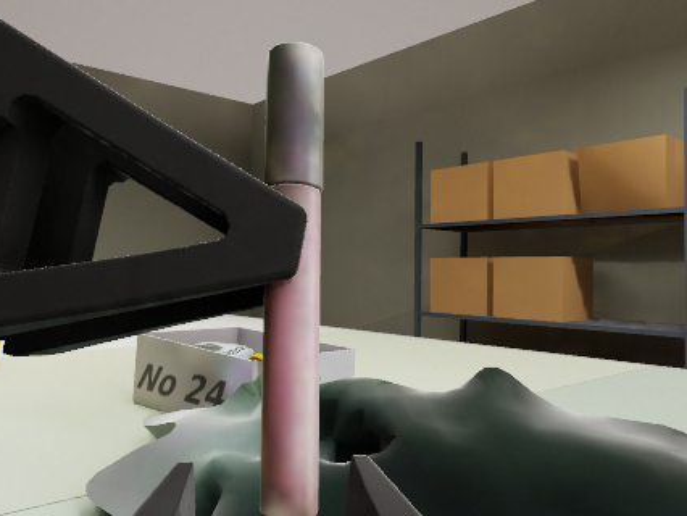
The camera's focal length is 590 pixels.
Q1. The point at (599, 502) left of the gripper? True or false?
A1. false

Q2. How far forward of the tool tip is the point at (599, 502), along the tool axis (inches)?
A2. 10 inches

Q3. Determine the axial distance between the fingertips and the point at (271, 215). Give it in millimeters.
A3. 27 millimeters

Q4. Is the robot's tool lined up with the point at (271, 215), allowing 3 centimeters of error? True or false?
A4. false

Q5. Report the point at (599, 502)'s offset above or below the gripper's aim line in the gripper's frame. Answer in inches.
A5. down: 11 inches

